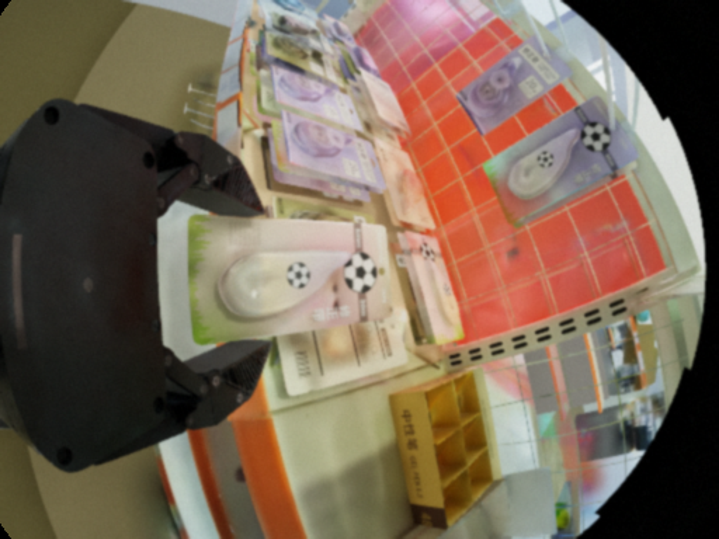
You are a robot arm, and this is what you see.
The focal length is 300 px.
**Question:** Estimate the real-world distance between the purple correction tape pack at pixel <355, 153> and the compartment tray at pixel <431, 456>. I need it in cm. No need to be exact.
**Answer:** 37 cm

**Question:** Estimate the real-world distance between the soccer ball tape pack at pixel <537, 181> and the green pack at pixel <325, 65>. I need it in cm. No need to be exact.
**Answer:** 39 cm

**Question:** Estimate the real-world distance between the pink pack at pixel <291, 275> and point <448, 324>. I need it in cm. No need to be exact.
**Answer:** 27 cm

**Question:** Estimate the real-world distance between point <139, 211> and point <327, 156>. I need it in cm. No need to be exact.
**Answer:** 29 cm

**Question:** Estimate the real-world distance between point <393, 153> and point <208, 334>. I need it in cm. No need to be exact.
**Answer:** 42 cm

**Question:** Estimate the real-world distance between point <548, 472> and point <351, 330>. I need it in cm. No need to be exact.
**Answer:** 35 cm

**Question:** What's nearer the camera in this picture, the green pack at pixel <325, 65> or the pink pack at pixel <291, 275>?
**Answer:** The pink pack

